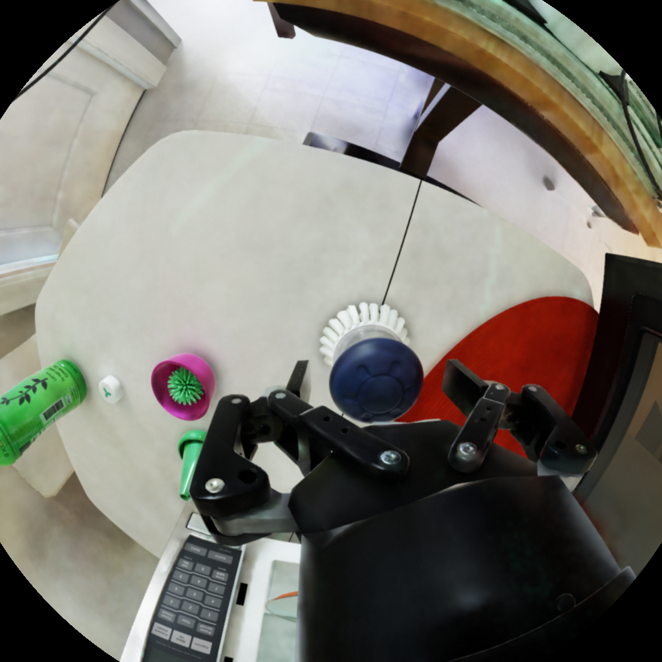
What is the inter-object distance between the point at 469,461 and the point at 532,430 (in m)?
0.078

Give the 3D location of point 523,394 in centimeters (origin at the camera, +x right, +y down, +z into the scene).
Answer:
(9.4, 3.1, 10.7)

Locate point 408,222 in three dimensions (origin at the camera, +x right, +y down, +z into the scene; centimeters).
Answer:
(6.0, -8.5, 19.3)

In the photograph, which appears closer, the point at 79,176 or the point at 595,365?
the point at 595,365

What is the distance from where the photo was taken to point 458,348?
221 millimetres

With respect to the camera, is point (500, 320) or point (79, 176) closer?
point (500, 320)

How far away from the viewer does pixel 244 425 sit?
0.343 feet

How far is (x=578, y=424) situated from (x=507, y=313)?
187 mm

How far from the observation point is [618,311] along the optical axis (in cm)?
16.0

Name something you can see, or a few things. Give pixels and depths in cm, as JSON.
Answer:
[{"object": "white bottle cap", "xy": [113, 393], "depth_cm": 22.9}, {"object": "dish brush", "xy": [364, 384], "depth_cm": 14.6}, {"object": "green tea bottle", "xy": [66, 392], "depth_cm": 20.5}]

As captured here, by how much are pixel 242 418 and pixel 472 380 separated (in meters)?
0.112

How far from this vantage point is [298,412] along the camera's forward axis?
0.325 ft

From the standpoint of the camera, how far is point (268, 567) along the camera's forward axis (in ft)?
0.792

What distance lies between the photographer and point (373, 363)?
14.4cm

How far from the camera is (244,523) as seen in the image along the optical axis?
6.2 centimetres

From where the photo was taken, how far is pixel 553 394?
240 millimetres

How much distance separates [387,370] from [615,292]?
0.264 meters

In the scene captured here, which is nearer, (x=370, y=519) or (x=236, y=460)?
(x=370, y=519)
